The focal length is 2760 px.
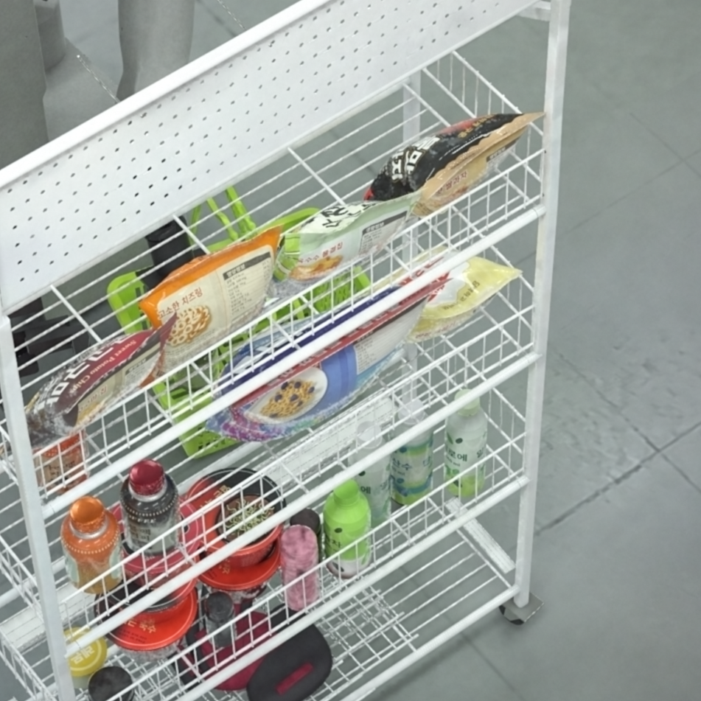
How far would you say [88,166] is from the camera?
400.6cm

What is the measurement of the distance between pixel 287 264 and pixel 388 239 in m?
0.127

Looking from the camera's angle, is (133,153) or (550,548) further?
(550,548)

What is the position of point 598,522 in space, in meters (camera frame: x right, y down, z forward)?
(0.352, 0.244, 3.911)

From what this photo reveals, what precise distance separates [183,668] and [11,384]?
1.054 m

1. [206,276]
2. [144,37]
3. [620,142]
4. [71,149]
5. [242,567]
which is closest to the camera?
[71,149]

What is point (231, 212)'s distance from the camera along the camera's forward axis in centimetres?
426.6

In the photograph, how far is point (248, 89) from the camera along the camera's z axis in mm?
2575

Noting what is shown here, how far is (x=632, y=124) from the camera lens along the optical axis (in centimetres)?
435.9

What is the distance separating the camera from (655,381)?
4.057 m

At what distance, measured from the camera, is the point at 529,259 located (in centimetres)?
420.0

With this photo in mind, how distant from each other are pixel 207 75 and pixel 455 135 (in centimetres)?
50.4

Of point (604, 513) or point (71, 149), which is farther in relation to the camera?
point (604, 513)

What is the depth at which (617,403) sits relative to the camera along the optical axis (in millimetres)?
4035

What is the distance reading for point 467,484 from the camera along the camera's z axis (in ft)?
11.359

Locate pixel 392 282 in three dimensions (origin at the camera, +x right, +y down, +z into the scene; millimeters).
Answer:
(45, -73, 2985)

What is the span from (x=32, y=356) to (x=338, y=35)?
78.1cm
